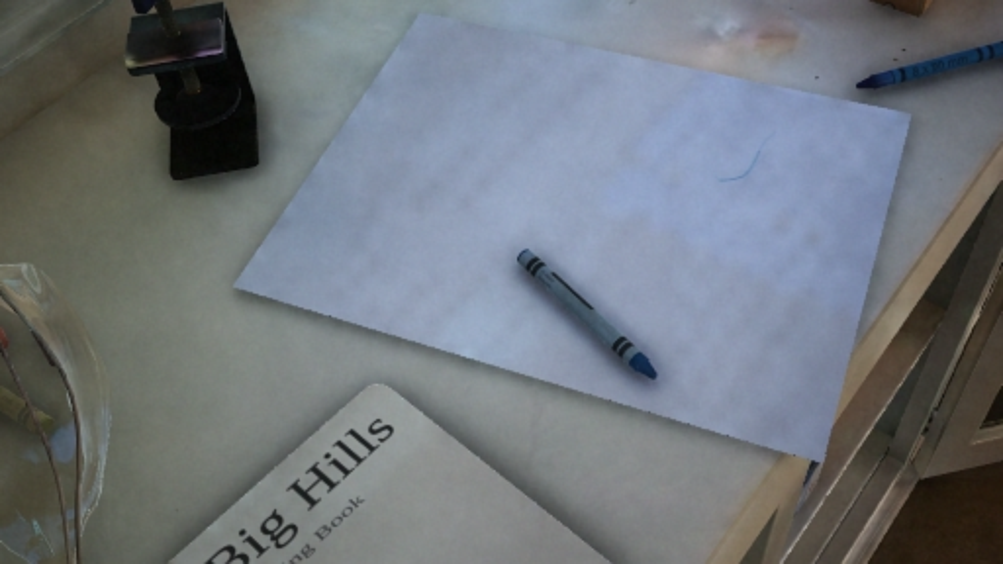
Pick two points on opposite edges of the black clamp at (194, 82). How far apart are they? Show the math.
True span ≈ 4.9 cm
Edge pixels: (156, 95), (244, 67)
Span in the image = √((244 − 156)² + (95 − 67)²) = 92 px
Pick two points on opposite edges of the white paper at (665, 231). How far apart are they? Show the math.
True span ≈ 27.8 cm
Edge pixels: (335, 137), (867, 289)
Span in the image = √((867 − 335)² + (289 − 137)²) = 553 px
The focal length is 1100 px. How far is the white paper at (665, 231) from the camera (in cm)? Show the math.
Depth = focal length × true span / span in the image = 1100 × 27.8 / 553 = 55.3 cm
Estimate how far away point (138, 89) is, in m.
0.625
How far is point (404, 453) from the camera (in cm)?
44.8
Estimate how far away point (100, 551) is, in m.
0.447
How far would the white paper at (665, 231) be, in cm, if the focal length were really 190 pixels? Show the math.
Depth = focal length × true span / span in the image = 190 × 27.8 / 553 = 9.6 cm
